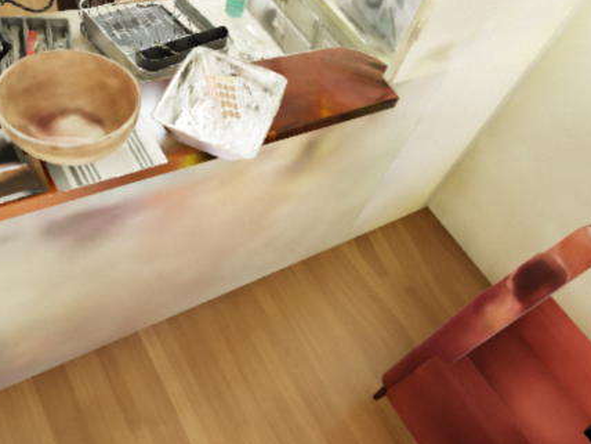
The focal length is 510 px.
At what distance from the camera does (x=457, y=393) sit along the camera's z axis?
5.221 feet

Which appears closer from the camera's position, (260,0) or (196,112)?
(196,112)

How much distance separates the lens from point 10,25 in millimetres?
1471

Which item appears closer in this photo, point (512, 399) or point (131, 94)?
point (131, 94)

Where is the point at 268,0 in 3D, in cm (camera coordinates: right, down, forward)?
(-12.8, -104.6, 240.6)

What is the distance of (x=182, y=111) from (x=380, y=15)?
106.6 centimetres

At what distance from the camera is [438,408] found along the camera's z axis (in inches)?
66.75

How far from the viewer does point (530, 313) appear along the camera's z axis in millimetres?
1876

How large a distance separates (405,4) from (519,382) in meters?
1.410

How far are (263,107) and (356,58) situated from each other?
445mm

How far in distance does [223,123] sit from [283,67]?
317 millimetres

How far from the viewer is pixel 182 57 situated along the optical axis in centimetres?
141.4

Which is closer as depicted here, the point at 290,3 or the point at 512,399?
the point at 512,399

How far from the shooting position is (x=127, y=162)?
1.121 meters

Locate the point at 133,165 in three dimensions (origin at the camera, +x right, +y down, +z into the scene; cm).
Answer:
(-36.0, -12.6, 112.1)

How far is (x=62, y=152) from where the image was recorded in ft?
3.141

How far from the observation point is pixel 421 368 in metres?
1.710
